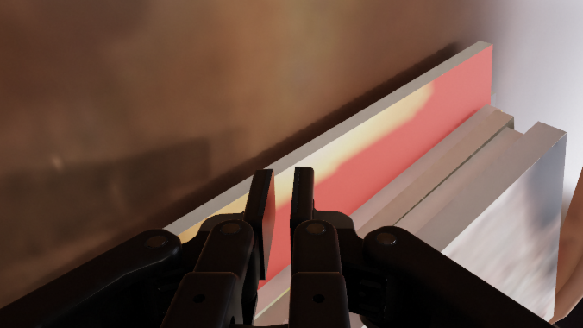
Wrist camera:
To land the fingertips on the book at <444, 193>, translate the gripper 83mm to the right, 34mm down and 59mm forward.
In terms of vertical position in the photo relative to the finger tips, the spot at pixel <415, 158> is further up.
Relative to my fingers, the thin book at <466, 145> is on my right.
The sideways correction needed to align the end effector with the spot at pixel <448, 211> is 81mm to the right.
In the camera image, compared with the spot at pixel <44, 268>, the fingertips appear higher.
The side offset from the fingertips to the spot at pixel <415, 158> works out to 72mm to the right.
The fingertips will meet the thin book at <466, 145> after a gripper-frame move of 101mm to the right, 17mm down and 84mm forward.
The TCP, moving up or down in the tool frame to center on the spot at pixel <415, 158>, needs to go 27mm down.
